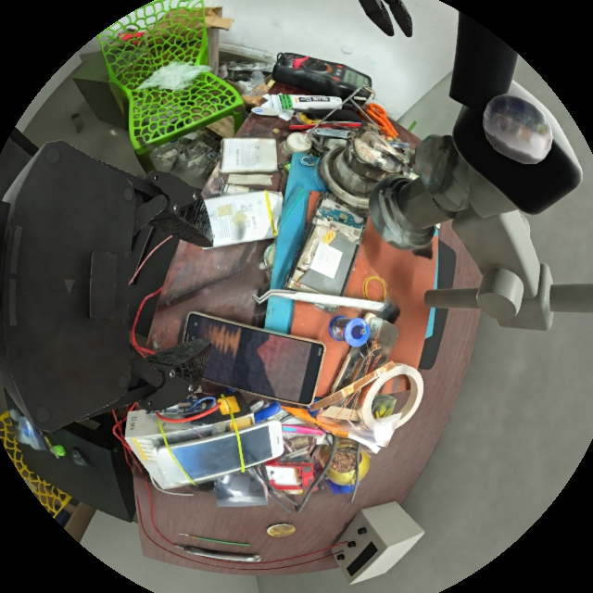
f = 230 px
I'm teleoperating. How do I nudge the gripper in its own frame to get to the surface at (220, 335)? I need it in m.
left 0.018 metres / down 0.049 metres / forward 0.057 metres
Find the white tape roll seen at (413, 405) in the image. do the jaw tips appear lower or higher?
higher
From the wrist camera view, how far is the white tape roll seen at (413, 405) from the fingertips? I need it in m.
0.310 metres
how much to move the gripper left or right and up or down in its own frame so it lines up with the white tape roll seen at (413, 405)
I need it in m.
right 0.240 metres / down 0.164 metres
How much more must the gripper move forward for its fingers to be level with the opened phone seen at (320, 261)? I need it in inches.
3.1 inches
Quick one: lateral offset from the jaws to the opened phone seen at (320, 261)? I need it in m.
right 0.096 metres
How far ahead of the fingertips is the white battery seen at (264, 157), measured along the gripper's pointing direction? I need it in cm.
9.0 centimetres
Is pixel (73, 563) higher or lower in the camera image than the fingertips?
lower
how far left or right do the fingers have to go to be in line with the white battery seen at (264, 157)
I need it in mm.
right 21 millimetres
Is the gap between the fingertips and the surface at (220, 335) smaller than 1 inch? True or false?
false
